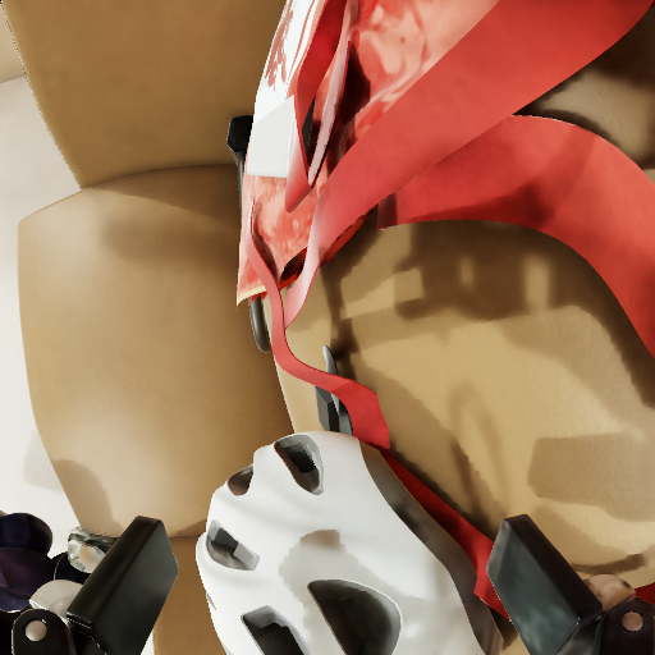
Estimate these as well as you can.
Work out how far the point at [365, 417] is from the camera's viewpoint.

The depth is 17.4 cm.

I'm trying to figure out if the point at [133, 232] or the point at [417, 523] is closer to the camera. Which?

The point at [417, 523] is nearer the lens.

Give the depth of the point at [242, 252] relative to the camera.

22.5 cm or so.

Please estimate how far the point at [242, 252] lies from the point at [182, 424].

I get 28.9 cm.

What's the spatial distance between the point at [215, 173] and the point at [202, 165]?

Just about 2.4 cm.

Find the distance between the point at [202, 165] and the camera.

I'd say 42.6 cm.

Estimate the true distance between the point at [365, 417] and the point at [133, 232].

My estimate is 39.6 cm.

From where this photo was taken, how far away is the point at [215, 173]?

I'd say 43.4 cm.

